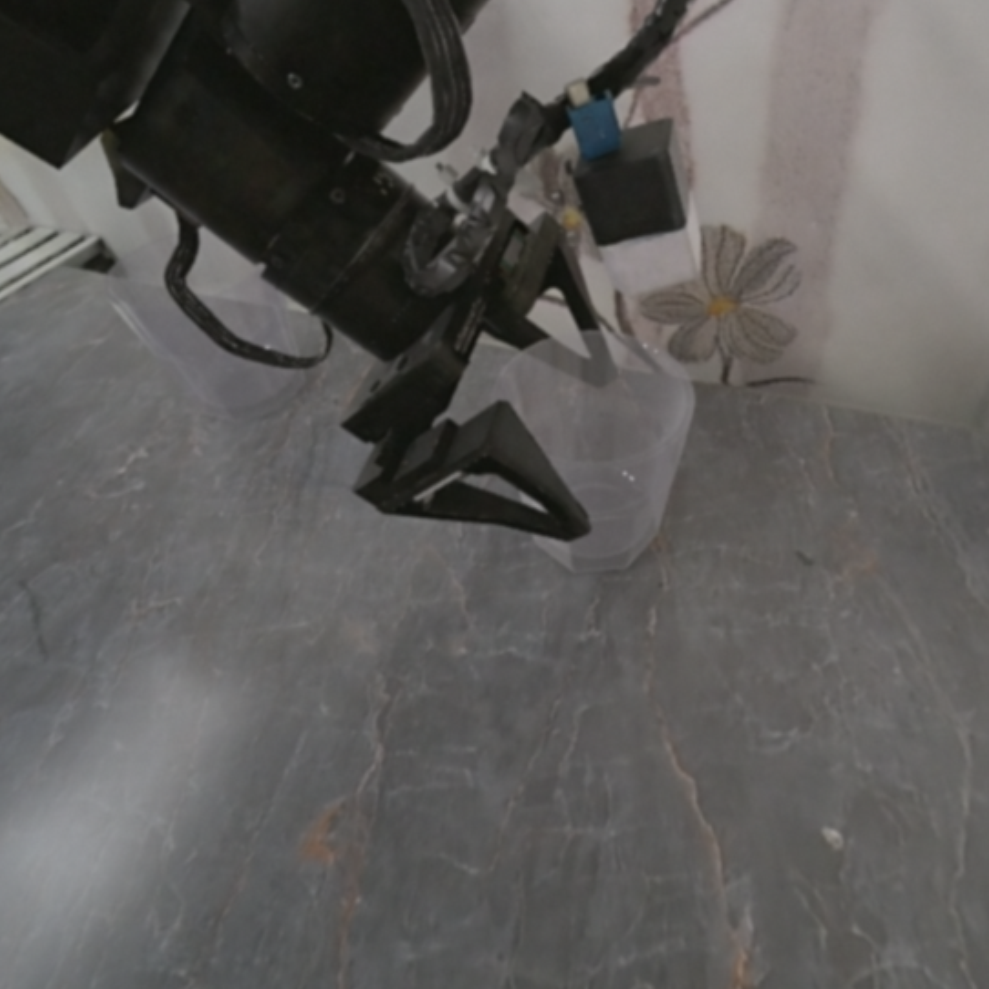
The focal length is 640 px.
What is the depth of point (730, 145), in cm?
34.6
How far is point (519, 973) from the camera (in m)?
0.204
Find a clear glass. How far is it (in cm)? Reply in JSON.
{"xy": [595, 437], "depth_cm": 33.0}
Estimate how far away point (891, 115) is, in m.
0.313
